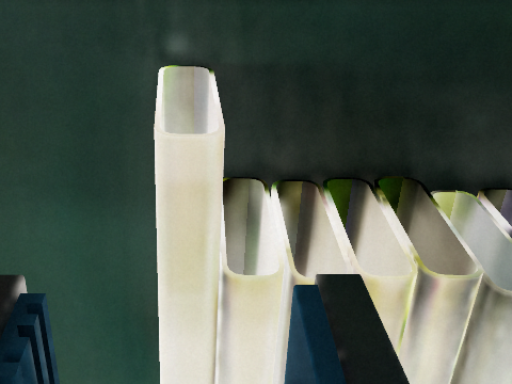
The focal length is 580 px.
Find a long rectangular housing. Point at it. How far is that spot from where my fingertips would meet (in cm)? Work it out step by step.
Where the fingertips would meet: at (171, 344), depth ≈ 8.0 cm
Long rectangular housing: at (190, 255), depth ≈ 10.5 cm
Forward = object depth − fingertip depth = 10.5 − 8.0 = 2.5 cm
Right of the fingertips ≈ 0.2 cm
Down from the fingertips ≈ -1.0 cm
Distance = √(forward² + right² + down²) = √(2.5² + 0.2² + (-1.0)²) = 2.7 cm
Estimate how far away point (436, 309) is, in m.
0.112
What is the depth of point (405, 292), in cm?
11.0
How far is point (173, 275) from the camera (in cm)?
10.7
